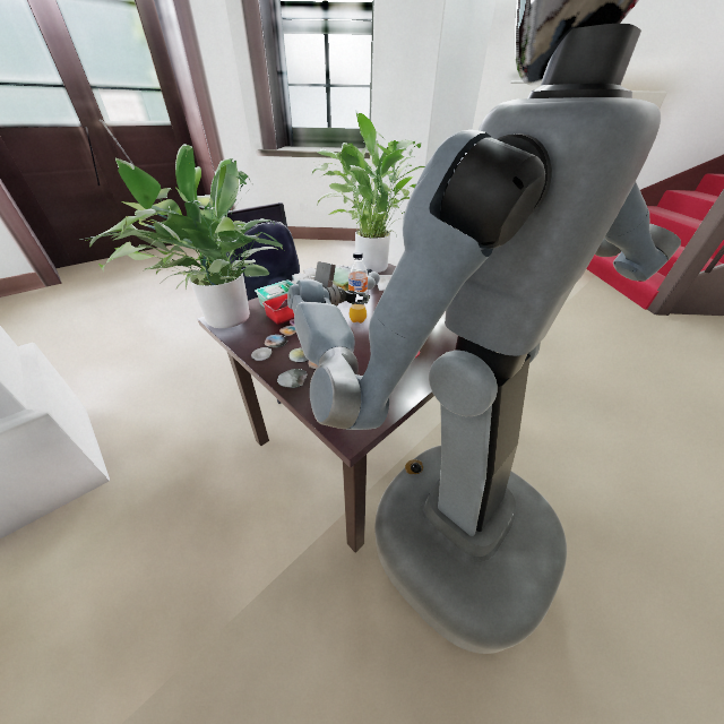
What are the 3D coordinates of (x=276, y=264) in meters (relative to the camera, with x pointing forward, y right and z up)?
(1.594, -0.432, 0.495)

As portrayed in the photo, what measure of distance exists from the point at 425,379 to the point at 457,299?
33.4cm

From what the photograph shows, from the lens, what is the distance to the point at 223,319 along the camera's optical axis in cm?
105.8

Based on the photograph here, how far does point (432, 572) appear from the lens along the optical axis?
0.897 meters

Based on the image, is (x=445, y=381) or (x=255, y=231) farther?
(x=255, y=231)

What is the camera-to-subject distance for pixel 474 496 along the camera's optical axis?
0.803 meters

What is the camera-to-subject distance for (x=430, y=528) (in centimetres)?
98.3

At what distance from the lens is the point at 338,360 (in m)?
0.542

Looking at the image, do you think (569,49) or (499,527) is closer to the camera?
(569,49)

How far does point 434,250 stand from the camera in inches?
14.42

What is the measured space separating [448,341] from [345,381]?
0.634 m

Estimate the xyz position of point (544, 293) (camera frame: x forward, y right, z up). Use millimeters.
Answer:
(491, 285, 107)

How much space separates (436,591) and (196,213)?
1.224 metres

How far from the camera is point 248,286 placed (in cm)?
156.5

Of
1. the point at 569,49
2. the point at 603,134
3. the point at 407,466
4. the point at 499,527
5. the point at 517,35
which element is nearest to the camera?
the point at 603,134

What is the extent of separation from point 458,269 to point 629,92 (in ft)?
1.065

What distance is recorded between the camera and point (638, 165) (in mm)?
415
